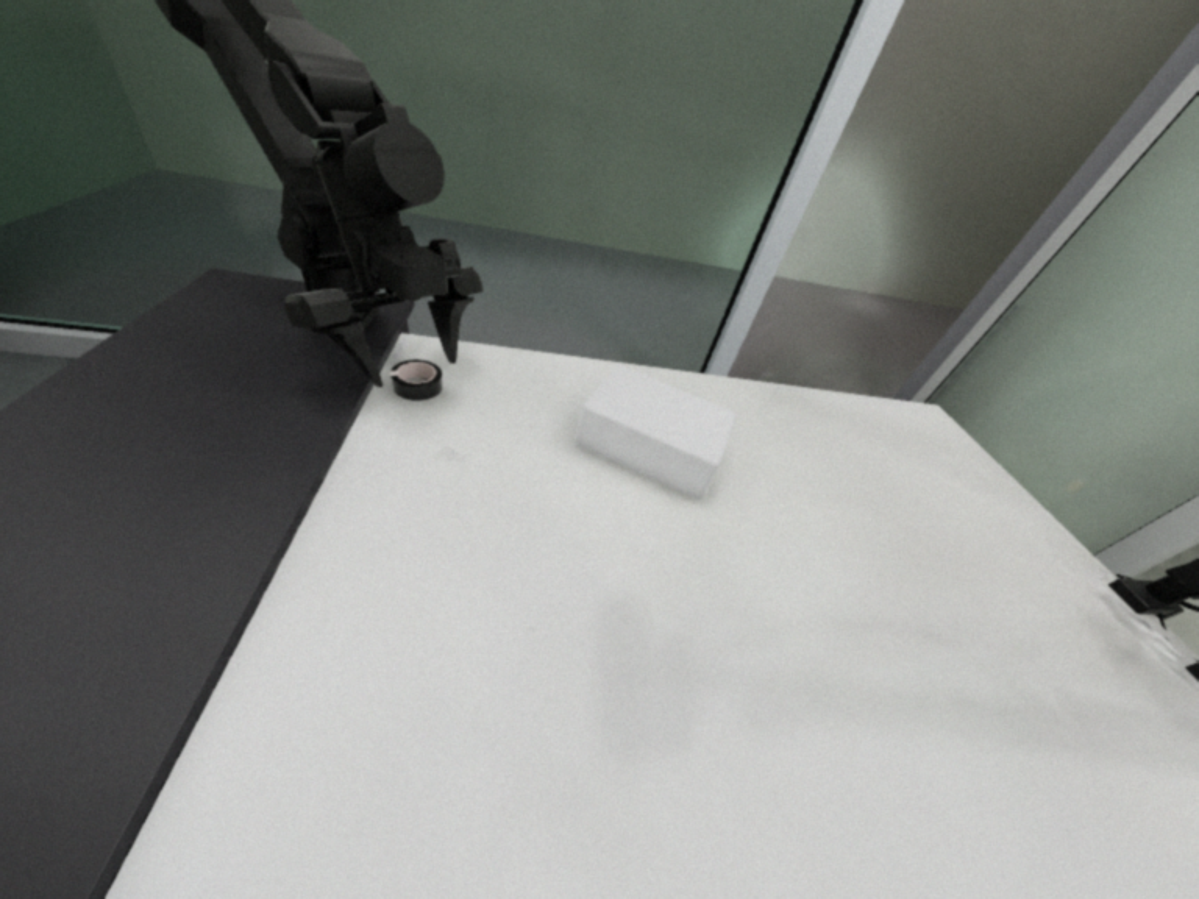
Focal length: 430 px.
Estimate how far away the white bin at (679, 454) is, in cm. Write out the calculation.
Physical span ~ 15.0 cm
Opposite edges: (588, 399), (722, 458)
Apparent span = sqrt((722 - 588)**2 + (458 - 399)**2) = 146 px
Depth = focal length * physical span / apparent span = 430 * 15.0 / 146 = 44.2 cm
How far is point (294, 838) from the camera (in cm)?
22.4
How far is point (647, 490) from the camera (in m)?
0.456
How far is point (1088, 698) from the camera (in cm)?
37.9
